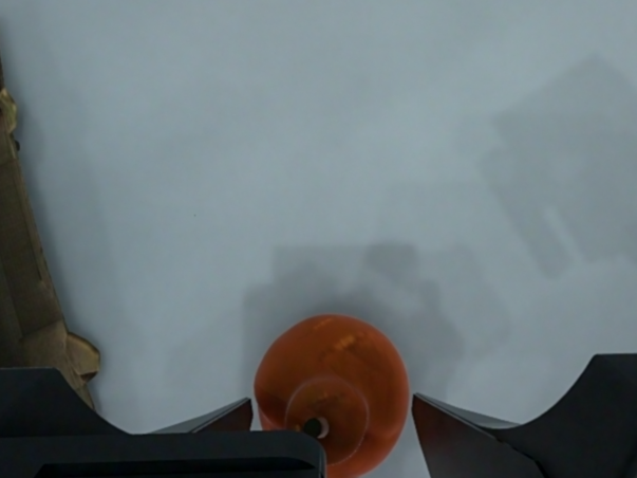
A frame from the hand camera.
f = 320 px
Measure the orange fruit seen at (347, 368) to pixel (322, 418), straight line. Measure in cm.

about 2.6 centimeters

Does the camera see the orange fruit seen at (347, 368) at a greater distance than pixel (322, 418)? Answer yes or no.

yes

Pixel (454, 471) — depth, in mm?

about 102 millimeters

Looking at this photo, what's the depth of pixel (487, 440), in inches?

about 3.2 inches

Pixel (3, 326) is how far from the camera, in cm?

about 22.1 centimeters

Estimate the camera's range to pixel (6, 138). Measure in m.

about 0.238 meters

